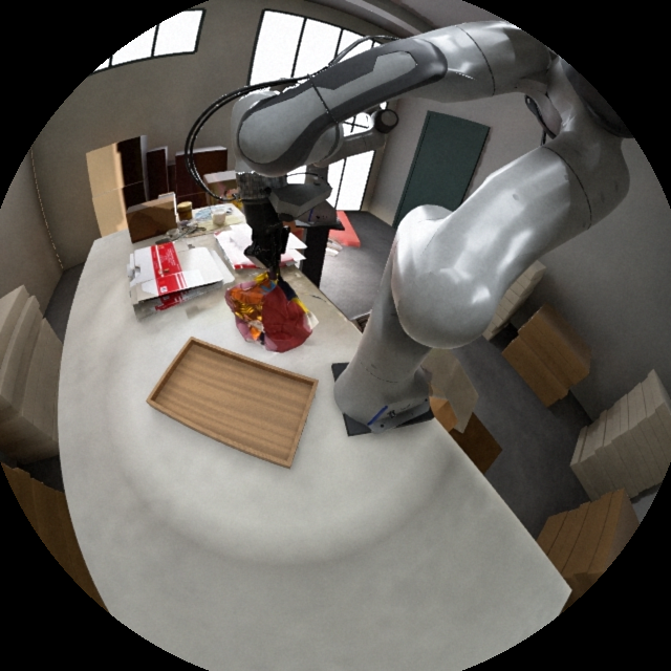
[request] How far into the scene is the spot at (278, 280), counting from the camera?
a) 19 in
b) 41 in
[reply] a) 19 in
[request] How far into the scene is the brown carton at pixel (163, 213), counting from the camera?
a) 31 in
b) 19 in
[reply] a) 31 in
[request] How far into the scene is the colourful crumpled sheet at pixel (264, 308), counting from the camera?
a) 9 in
b) 6 in
c) 20 in
d) 13 in
[reply] c) 20 in
[request] How far into the scene is the flattened box at pixel (188, 268), counting from the camera?
a) 56 in
b) 26 in
[reply] b) 26 in
[request] How far into the scene is the spot at (435, 273), counting from the camera?
a) 4 in
b) 7 in
[reply] b) 7 in
[request] How far into the scene is the wooden tray wall at pixel (156, 389), counting from the camera?
a) 10 in
b) 16 in
[reply] b) 16 in
[request] For this image, is the camera closer to the spot at (452, 401) or not, when compared with the spot at (286, 447)?
a) Yes
b) No
[reply] b) No
